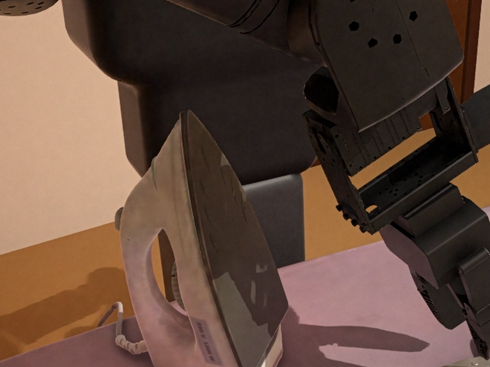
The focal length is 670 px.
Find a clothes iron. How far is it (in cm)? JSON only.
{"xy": [205, 187], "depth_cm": 51.9}
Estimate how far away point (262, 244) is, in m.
0.593
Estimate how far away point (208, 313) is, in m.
0.531
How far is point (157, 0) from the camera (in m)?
0.650
